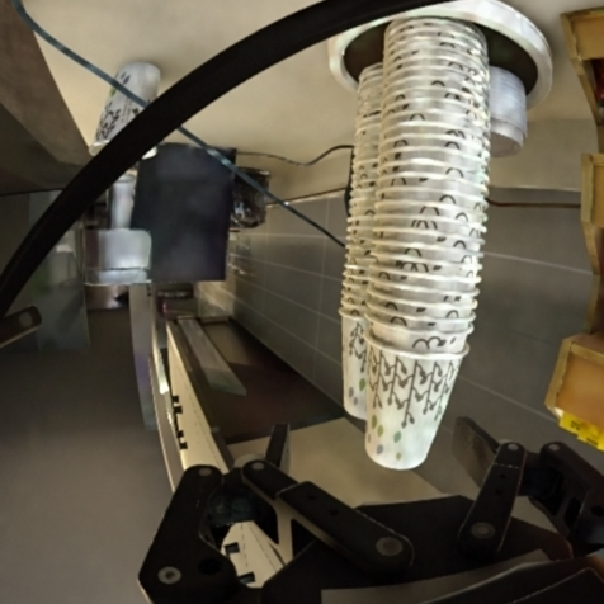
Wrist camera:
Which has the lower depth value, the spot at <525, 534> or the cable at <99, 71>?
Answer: I'd say the spot at <525, 534>.
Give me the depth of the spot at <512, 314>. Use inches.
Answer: It's 15.3in away.
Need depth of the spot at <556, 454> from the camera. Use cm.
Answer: About 8.3cm.
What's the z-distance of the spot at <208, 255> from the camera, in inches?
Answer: 28.6in or so.
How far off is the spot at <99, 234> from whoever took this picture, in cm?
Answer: It's about 60.1cm away.
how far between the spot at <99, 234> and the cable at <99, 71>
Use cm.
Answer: It comes to 50.2cm.
